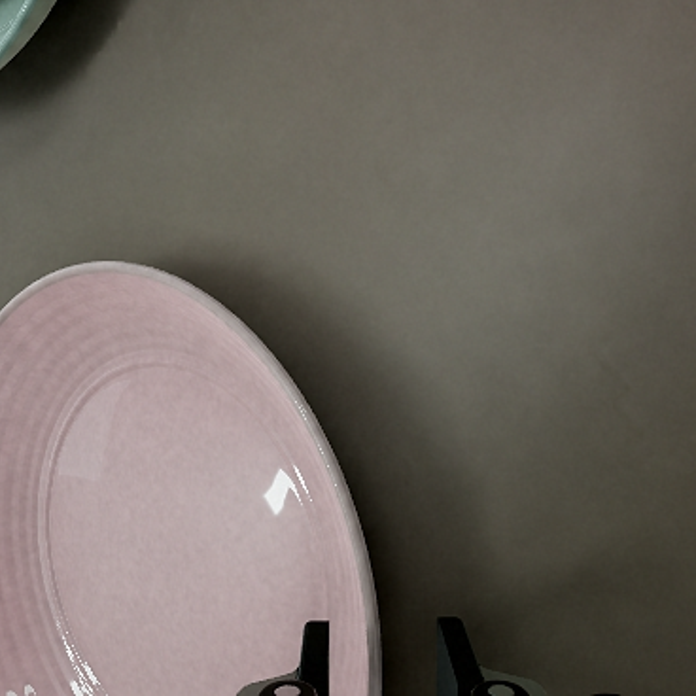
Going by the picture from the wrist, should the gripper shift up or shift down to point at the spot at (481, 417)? Up
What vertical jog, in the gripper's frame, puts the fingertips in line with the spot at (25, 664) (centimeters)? Down: 4.9 centimetres
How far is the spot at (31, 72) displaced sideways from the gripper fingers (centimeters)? Left: 13.0 centimetres
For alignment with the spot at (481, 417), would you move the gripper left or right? Right
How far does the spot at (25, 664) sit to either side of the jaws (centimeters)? Left: 13.0 centimetres
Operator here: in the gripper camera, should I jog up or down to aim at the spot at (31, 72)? Up
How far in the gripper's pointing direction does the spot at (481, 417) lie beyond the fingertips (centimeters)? ~0.5 centimetres
